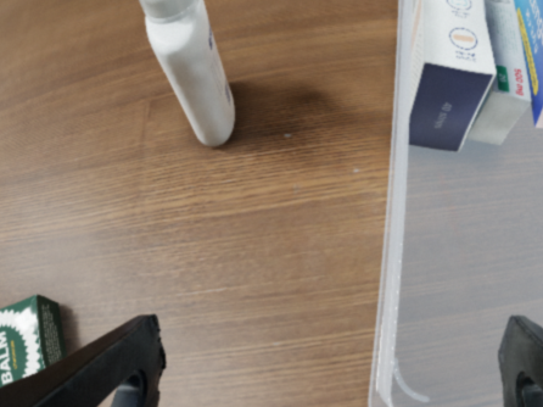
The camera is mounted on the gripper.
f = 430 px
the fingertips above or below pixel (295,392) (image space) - above
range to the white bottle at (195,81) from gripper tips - 16.7 cm
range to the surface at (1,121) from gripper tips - 36.9 cm
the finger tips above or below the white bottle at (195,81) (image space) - below
